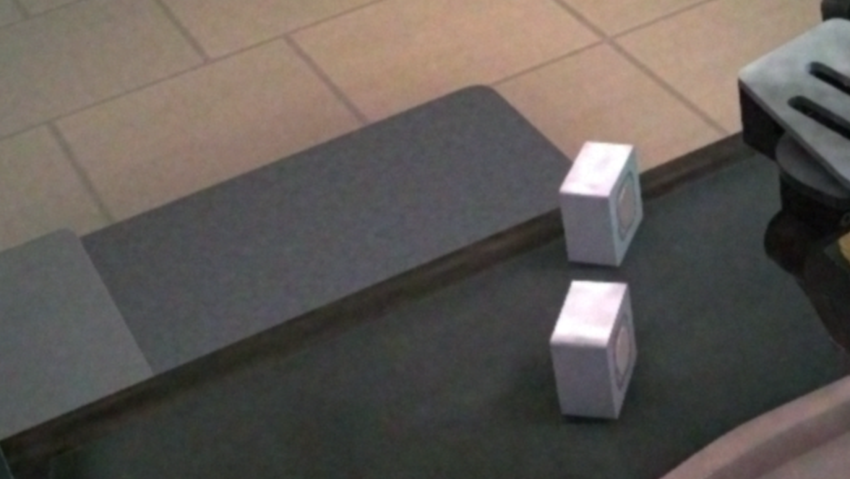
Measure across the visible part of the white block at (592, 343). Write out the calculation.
Actual size ≈ 5.0 cm
Opposite edges: (592, 282), (592, 416)
Size in the image = 416 − 282 = 134 px
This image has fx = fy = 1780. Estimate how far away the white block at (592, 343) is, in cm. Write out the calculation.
Distance = focal length × actual size ÷ size in the image = 1780 × 5.0 ÷ 134 = 66.4 cm
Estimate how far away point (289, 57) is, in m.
2.448
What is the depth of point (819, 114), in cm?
51.8
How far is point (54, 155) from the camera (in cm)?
233.1
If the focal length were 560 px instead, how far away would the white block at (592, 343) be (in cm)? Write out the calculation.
Distance = focal length × actual size ÷ size in the image = 560 × 5.0 ÷ 134 = 20.9 cm
